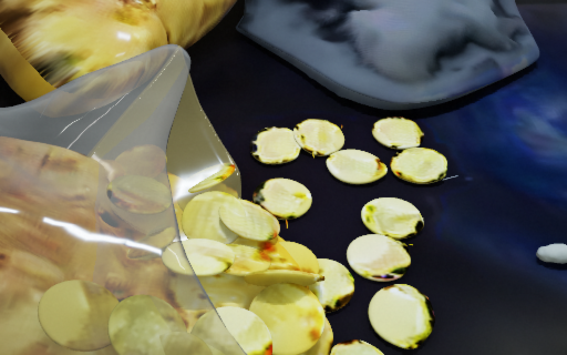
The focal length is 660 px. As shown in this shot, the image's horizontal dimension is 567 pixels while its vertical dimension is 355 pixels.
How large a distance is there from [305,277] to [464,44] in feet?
0.85

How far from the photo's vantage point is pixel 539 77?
49.2 cm

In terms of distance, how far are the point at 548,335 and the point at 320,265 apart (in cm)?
11.1

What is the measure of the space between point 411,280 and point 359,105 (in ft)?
0.51

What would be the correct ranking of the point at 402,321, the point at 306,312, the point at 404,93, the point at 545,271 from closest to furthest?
the point at 306,312, the point at 402,321, the point at 545,271, the point at 404,93

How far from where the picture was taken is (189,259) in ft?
0.97

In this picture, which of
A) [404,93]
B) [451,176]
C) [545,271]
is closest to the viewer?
[545,271]

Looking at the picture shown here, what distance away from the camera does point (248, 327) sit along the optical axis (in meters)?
0.27

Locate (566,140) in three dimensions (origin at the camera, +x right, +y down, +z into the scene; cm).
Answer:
(18.4, -2.4, 43.1)

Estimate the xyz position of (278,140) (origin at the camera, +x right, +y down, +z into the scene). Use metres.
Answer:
(-0.003, -0.023, 0.412)

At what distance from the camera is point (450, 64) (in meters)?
0.46

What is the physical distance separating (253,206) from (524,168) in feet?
0.57

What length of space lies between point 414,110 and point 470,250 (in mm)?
131

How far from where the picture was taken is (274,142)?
0.41 metres

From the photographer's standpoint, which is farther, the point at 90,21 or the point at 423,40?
the point at 423,40

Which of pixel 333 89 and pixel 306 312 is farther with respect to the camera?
pixel 333 89

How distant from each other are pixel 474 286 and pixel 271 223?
0.11m

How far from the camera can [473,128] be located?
1.435ft

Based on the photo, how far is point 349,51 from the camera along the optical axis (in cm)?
46.6

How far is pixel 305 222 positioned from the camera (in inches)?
14.25

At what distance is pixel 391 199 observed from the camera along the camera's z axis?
0.38 metres

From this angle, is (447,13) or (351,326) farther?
(447,13)

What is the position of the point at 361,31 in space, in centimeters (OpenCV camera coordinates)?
(5.5, -10.2, 46.7)
